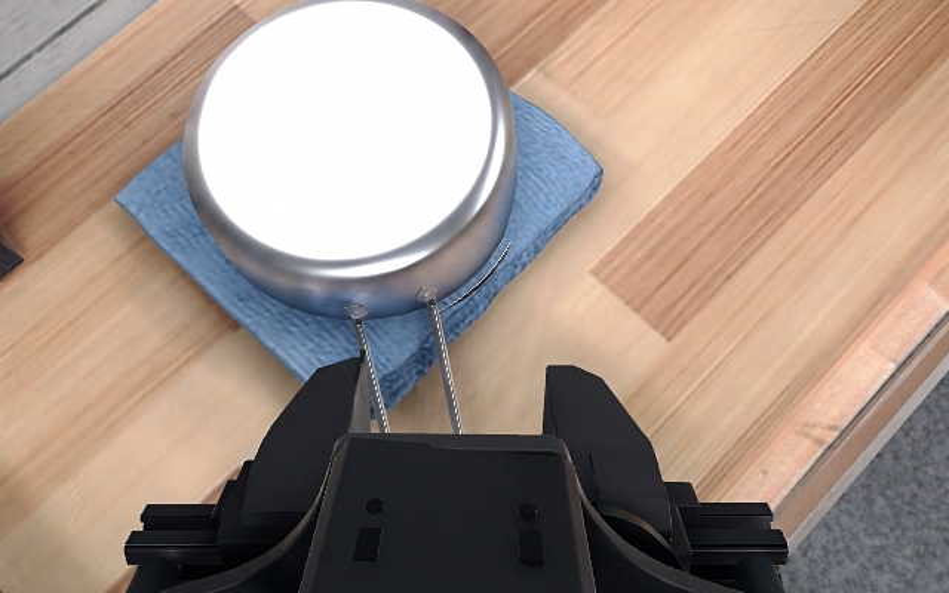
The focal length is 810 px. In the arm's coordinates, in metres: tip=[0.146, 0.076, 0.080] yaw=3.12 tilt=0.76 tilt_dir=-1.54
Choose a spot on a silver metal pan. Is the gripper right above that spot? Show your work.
Silver metal pan: at (344, 171)
Spot straight below the gripper: (473, 447)
Offset right in the image ≈ -0.031 m
Offset up in the image ≈ 0.065 m
Image right, in the arm's axes = (cos(yaw), sin(yaw)) = (cos(3.12), sin(3.12)) = (-1.000, 0.022)
Image up, in the arm's axes = (-sin(yaw), cos(yaw)) = (-0.022, -1.000)
Move = offset right × image right + offset up × image up = -0.031 × (-1.000, 0.022) + 0.065 × (-0.022, -1.000) = (0.030, -0.066) m
New position = tip + move = (0.146, 0.076) + (0.030, -0.066) = (0.176, 0.010) m
Distance to move = √(0.030² + (-0.066)²) = 0.072 m
Lined up (within 0.02 m)? 0.072 ≥ 0.02, so no
